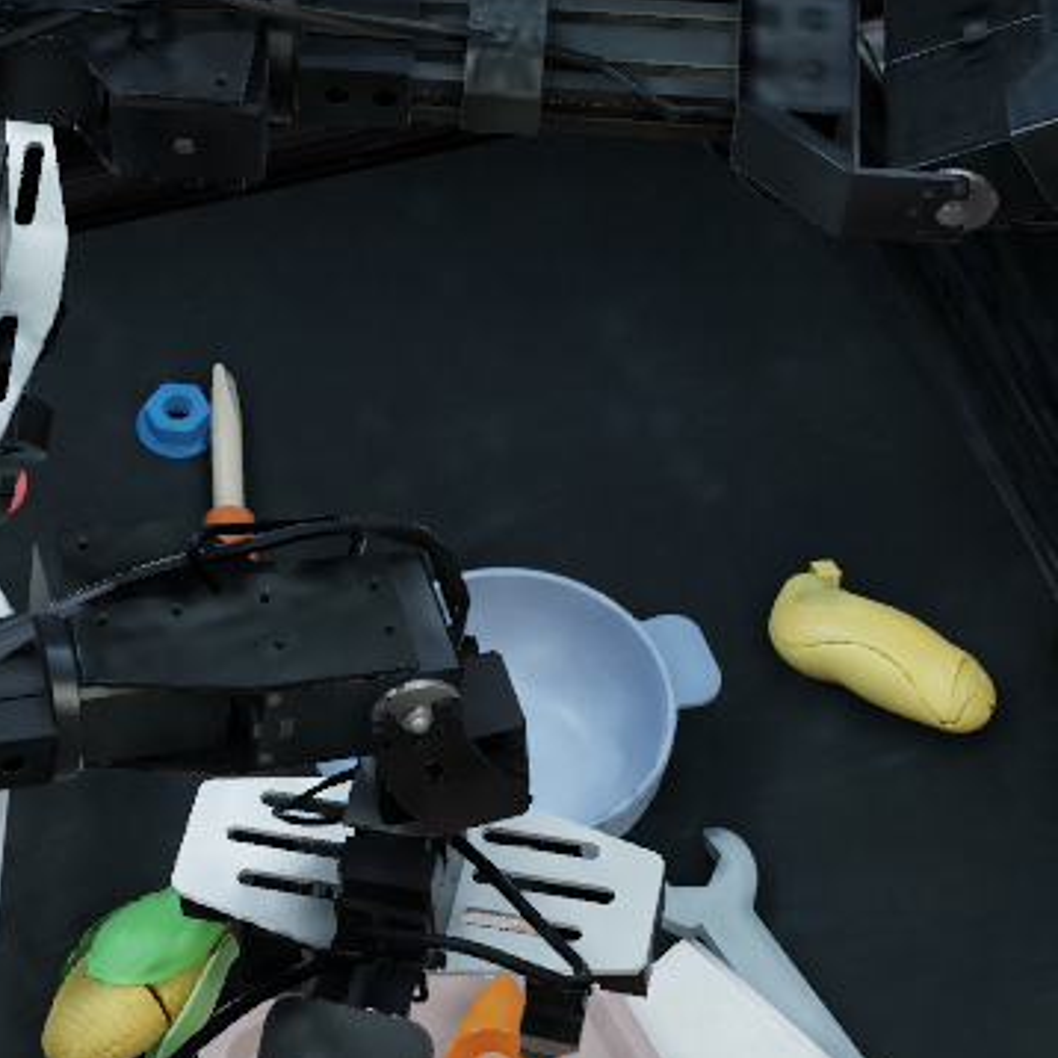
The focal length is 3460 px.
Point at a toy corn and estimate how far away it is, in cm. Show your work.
Location: (137, 961)
Edge pixels: (121, 910), (185, 975)
Span in pixels = √((185 − 121)² + (975 − 910)²) = 91 px
Actual span ≈ 3.2 cm
Distance = focal length × actual span ÷ span in pixels = 3460 × 3.2 ÷ 91 = 121.7 cm
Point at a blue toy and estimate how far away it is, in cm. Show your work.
Location: (161, 424)
Edge pixels: (174, 384), (174, 458)
Span in pixels = 458 − 384 = 74 px
Actual span ≈ 3.1 cm
Distance = focal length × actual span ÷ span in pixels = 3460 × 3.1 ÷ 74 = 144.9 cm
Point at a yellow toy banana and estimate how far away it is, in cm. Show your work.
Location: (935, 693)
Edge pixels: (780, 593), (980, 726)
Span in pixels = √((980 − 780)² + (726 − 593)²) = 240 px
Actual span ≈ 8.9 cm
Distance = focal length × actual span ÷ span in pixels = 3460 × 8.9 ÷ 240 = 128.3 cm
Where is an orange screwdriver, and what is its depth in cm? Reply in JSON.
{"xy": [220, 415], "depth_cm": 141.8}
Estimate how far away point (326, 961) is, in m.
1.023
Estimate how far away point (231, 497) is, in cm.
138.9
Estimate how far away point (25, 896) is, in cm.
128.8
